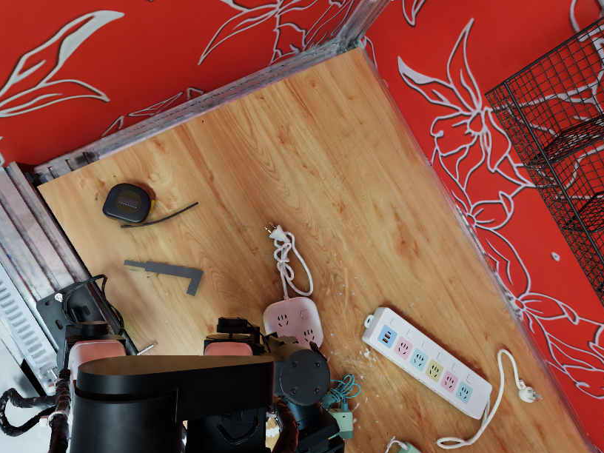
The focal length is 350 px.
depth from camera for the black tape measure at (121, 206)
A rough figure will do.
About 53 centimetres.
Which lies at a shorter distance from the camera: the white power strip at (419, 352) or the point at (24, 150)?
The point at (24, 150).
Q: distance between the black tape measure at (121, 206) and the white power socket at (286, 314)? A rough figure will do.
About 33 centimetres.
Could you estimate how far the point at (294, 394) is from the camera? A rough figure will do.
About 37 centimetres.
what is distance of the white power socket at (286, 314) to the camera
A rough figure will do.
About 61 centimetres.
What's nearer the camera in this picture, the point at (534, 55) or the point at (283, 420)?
The point at (283, 420).
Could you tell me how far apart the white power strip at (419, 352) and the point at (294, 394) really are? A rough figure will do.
About 41 centimetres.
